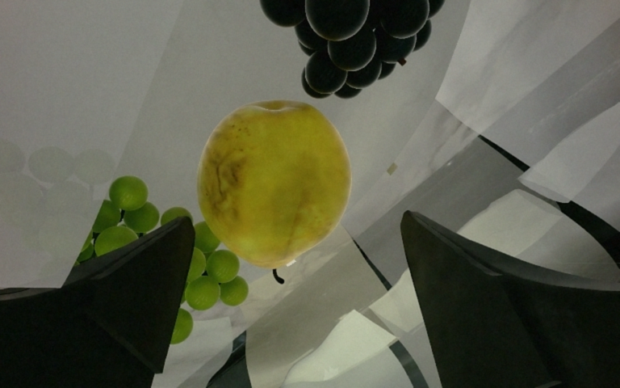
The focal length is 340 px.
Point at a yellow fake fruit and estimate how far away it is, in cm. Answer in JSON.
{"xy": [248, 201], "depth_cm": 13.3}
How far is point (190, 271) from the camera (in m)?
0.166
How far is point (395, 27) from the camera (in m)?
0.120
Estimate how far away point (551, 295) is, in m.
0.064
